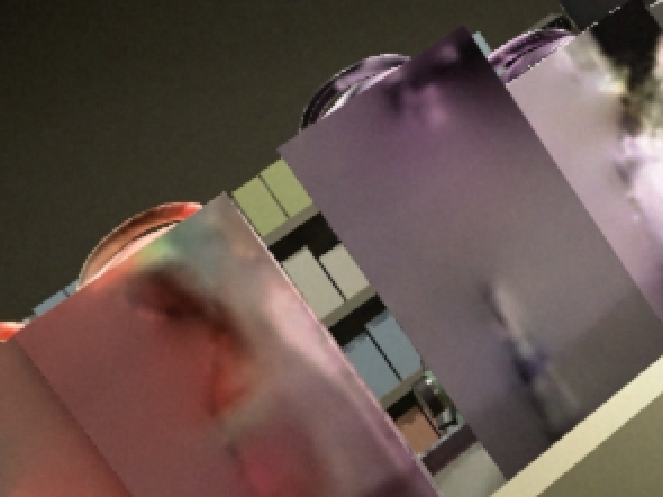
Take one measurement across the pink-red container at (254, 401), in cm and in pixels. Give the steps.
True span ~ 10.4 cm
Endpoints: (130, 494), (334, 342)
Span in the image = sqrt((334 - 130)**2 + (494 - 342)**2) = 254 px
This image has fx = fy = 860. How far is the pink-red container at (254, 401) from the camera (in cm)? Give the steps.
Depth = focal length * true span / span in the image = 860 * 10.4 / 254 = 35.2 cm
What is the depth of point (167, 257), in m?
0.367
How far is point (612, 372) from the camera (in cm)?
40.1
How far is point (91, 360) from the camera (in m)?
0.358
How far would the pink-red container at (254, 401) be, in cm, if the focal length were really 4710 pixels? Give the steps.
Depth = focal length * true span / span in the image = 4710 * 10.4 / 254 = 192.9 cm
